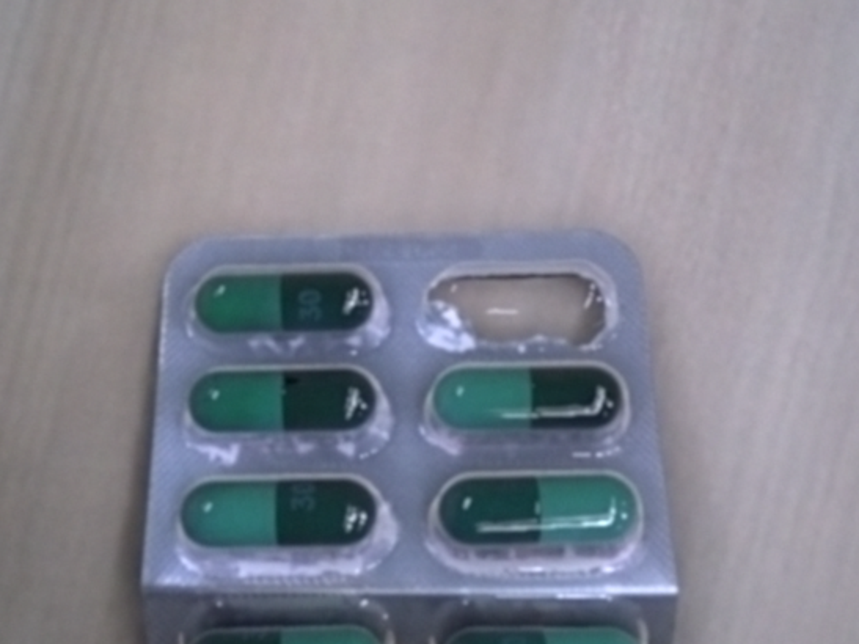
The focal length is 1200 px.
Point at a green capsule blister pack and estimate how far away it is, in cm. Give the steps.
Position in the image: (311, 636)
Opposite edges: (142, 557), (673, 548)
Span in pixels = sqrt((673 - 142)^2 + (557 - 548)^2) = 531 px
True span: about 5.6 cm
Depth = focal length * true span / span in pixels = 1200 * 5.6 / 531 = 12.7 cm
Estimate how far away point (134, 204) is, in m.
0.146
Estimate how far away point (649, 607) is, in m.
0.126
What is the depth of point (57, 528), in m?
0.145
